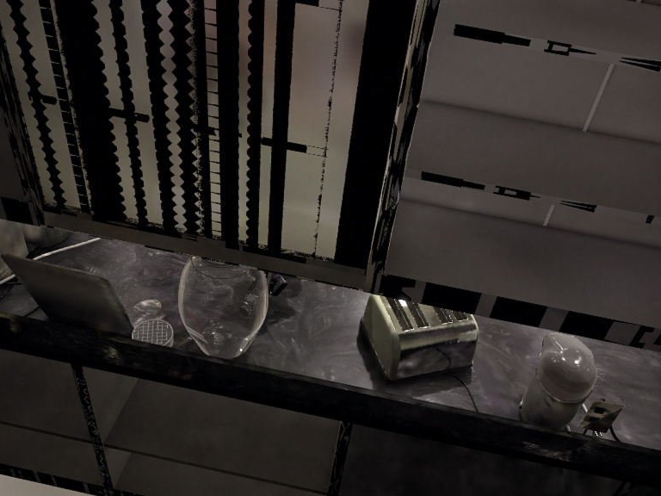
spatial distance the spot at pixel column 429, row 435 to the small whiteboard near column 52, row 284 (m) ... 1.08
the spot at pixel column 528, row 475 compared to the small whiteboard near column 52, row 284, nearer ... small whiteboard near column 52, row 284
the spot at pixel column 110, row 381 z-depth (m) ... 2.03
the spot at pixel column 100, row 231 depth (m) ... 1.47
